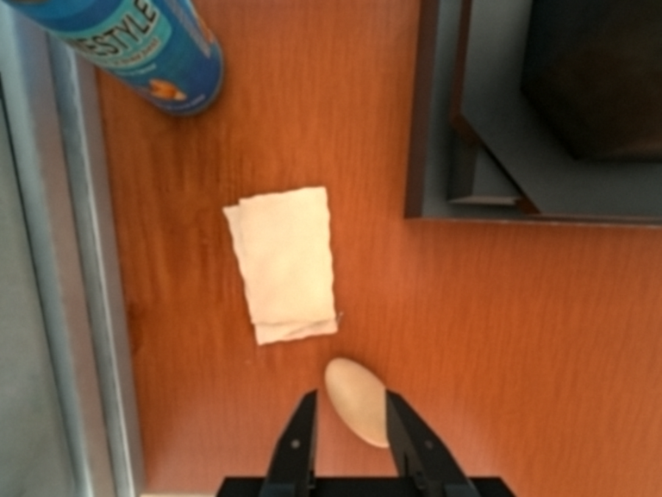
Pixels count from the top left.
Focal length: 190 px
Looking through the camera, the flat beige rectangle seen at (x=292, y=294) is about 159 mm away.
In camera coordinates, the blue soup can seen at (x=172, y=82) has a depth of 119 mm.
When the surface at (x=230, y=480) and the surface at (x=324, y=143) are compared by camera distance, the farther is the surface at (x=324, y=143).
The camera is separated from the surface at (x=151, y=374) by 175 mm.
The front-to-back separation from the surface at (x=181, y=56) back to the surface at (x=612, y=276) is 45 mm.
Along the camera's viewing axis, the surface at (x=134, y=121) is 149 mm out.
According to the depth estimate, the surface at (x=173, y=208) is 156 mm from the camera.
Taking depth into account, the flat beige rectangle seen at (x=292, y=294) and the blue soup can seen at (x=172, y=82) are 159 mm apart.
